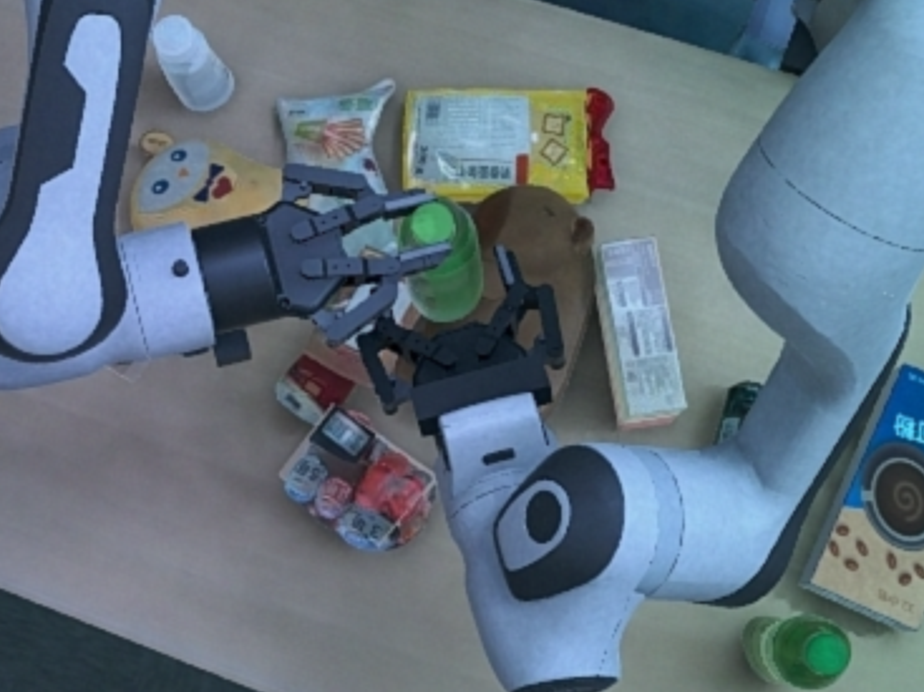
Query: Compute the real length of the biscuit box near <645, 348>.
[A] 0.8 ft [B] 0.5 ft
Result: B
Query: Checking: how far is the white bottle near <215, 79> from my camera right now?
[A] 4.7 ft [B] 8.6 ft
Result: A
